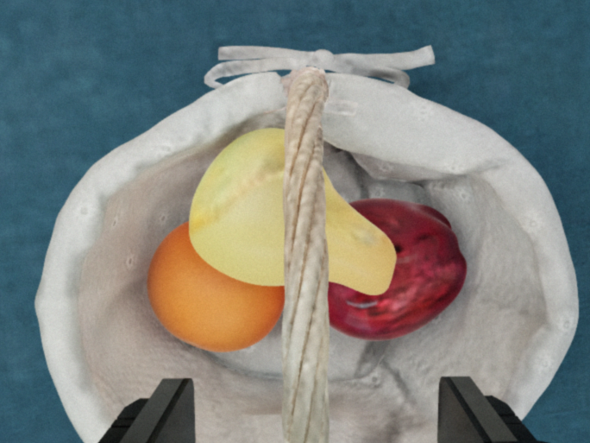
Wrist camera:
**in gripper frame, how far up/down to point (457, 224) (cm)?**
Up: 2.6 cm.

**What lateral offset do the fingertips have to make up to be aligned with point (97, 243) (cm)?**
Left: 9.6 cm.

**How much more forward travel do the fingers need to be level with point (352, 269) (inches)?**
4.4 in.

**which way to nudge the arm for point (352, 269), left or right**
Right.

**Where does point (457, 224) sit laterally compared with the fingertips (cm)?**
Right: 8.0 cm.

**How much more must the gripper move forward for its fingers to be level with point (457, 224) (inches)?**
7.2 in.

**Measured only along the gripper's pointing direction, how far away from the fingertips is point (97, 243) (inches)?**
4.9 in.

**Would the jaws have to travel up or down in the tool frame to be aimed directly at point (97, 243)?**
Up.

